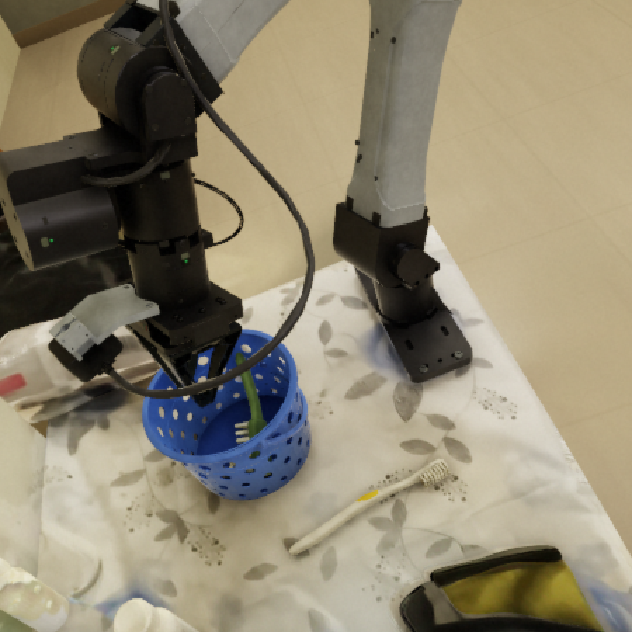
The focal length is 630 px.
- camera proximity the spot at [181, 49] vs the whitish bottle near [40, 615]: spot at [181, 49]
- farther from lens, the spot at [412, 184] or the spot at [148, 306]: spot at [412, 184]
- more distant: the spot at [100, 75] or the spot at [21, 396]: spot at [21, 396]
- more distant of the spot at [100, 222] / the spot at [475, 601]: spot at [475, 601]
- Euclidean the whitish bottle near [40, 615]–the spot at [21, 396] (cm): 26
